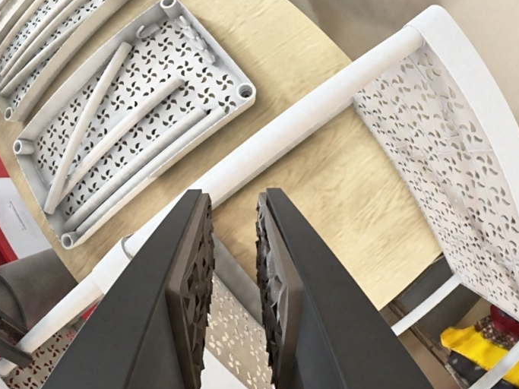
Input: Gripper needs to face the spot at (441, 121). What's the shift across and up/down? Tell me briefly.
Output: Translate 6.6 in right and 1.6 in up.
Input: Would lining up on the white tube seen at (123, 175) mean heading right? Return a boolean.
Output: false
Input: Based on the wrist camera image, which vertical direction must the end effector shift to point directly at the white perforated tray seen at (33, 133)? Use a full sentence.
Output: Shift up, then it points at the white perforated tray seen at (33, 133).
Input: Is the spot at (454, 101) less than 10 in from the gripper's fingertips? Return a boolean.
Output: true
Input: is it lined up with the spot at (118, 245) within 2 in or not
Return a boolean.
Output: false
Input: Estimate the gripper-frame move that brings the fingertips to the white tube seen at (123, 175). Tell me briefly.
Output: Go 5.7 in left, 1.4 in down and 10.4 in forward.
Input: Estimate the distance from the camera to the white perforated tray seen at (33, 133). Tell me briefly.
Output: Approximately 13.6 in.
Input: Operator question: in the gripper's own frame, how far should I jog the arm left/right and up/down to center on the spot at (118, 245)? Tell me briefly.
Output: Move the gripper 3.0 in left and 1.7 in down.
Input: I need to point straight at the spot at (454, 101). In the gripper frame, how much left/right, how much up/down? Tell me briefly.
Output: Move 6.2 in right and 2.2 in up.
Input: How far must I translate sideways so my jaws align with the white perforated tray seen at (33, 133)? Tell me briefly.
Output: Looks like 12.6 in left.
